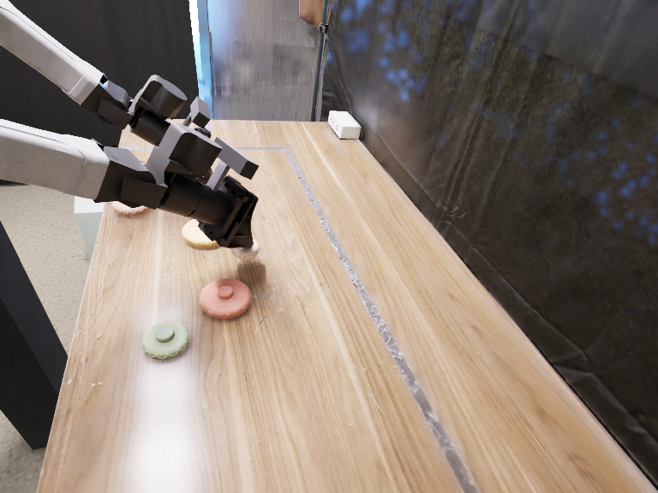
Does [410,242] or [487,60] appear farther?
[410,242]

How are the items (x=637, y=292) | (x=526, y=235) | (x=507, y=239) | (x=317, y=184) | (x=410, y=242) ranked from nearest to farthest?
(x=637, y=292) → (x=526, y=235) → (x=507, y=239) → (x=410, y=242) → (x=317, y=184)

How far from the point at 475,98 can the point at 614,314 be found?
17.64 inches

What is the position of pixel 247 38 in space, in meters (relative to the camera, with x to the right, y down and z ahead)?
(-0.477, -1.210, 2.192)

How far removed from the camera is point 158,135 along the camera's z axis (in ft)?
2.45

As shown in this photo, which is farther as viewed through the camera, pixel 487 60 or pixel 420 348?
pixel 487 60

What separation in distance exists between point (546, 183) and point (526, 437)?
0.39 metres

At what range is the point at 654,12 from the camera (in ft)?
1.43

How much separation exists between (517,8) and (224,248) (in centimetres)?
66.7

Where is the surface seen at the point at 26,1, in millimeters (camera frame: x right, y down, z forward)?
(-1413, -1145, 1756)

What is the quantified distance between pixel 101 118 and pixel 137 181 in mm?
334

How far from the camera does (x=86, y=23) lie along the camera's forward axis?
6.168ft

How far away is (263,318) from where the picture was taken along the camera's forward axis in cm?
63.5

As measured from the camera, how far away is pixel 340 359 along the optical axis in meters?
0.59

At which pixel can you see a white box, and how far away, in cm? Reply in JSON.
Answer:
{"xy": [342, 124], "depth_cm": 124.9}

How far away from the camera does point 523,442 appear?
0.53 m

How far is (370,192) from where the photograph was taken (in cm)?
101.9

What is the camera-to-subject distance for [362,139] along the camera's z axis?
129.0 cm
